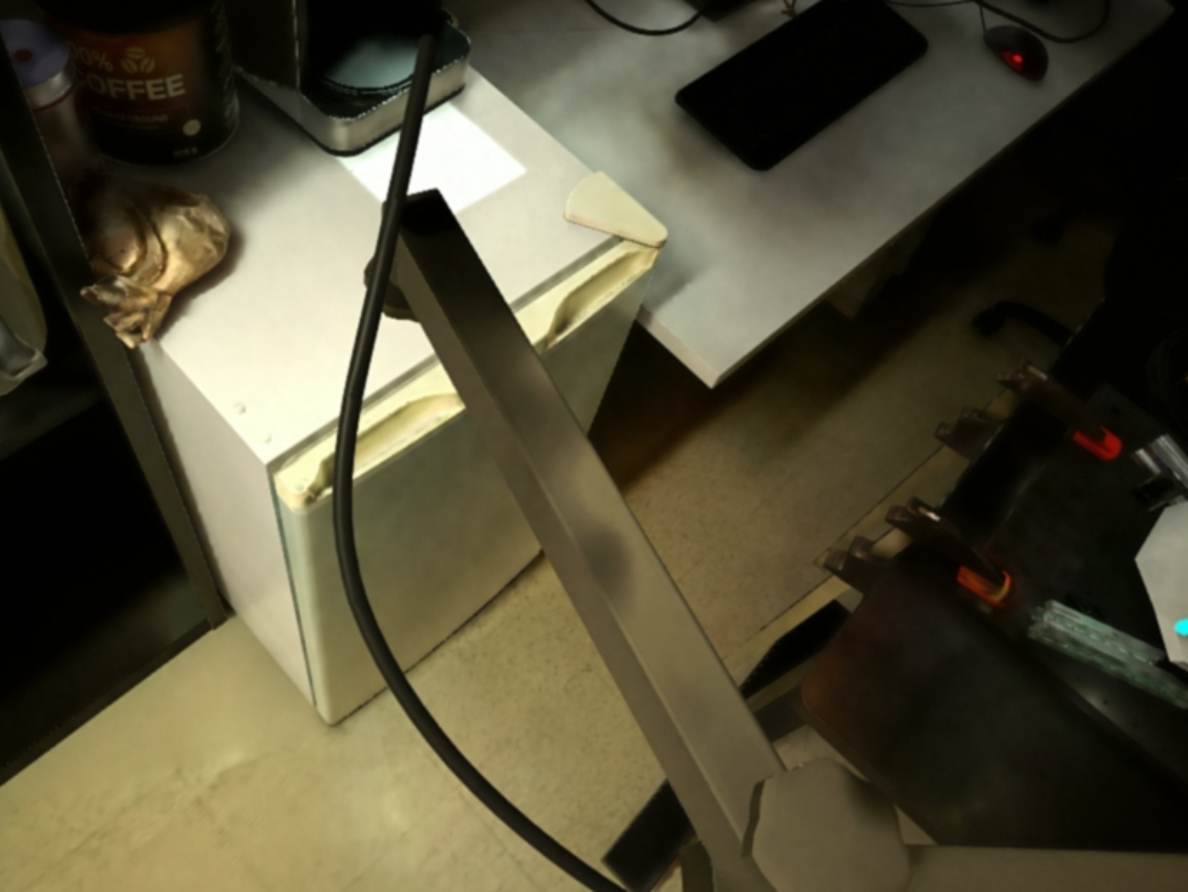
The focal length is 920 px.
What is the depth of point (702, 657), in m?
0.229
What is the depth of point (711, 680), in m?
0.227
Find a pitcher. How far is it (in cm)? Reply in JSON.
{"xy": [0, 327], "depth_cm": 72.4}
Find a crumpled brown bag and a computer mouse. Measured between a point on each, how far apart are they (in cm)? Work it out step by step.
Crumpled brown bag: pixel (128, 234), depth: about 79.4 cm
Computer mouse: pixel (1025, 63), depth: about 140.4 cm
Gap in the image plane: about 118.0 cm
Depth gap = 140.4 - 79.4 = 61.0 cm
Total distance = sqrt(gap in the image plane^2 + depth gap^2) = sqrt(118.0^2 + 61.0^2) = 132.8 cm
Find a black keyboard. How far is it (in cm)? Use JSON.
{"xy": [843, 49], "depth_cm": 135.8}
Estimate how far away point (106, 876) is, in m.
1.343
